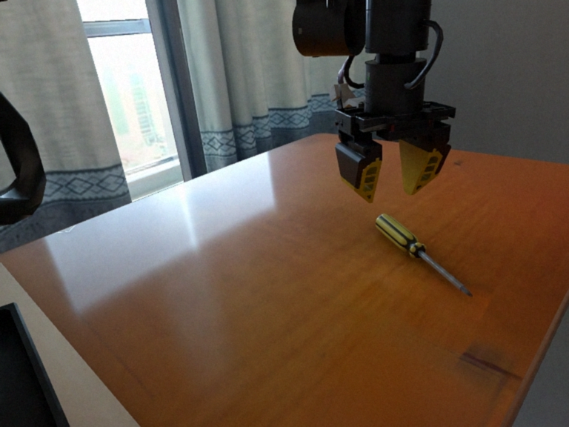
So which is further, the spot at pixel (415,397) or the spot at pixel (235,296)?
The spot at pixel (235,296).
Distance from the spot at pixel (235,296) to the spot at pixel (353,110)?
23 cm.
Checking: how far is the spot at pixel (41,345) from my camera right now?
31 cm.
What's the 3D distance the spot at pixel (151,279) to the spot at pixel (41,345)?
14 cm.
